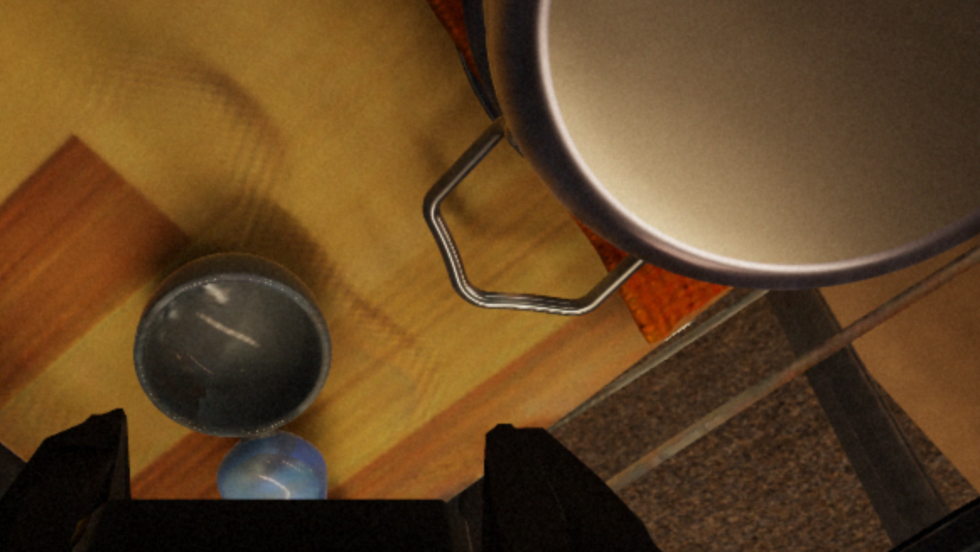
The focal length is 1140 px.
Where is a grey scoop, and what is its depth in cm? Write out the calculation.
Location: (220, 318)
Edge pixels: (136, 376), (328, 376)
Size in pixels = 328 - 136 = 192 px
Real size ≈ 3.4 cm
Depth = focal length * real size / size in pixels = 1140 * 3.4 / 192 = 20.2 cm
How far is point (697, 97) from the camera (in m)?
0.154
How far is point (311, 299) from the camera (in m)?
0.201
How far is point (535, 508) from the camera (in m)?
0.126
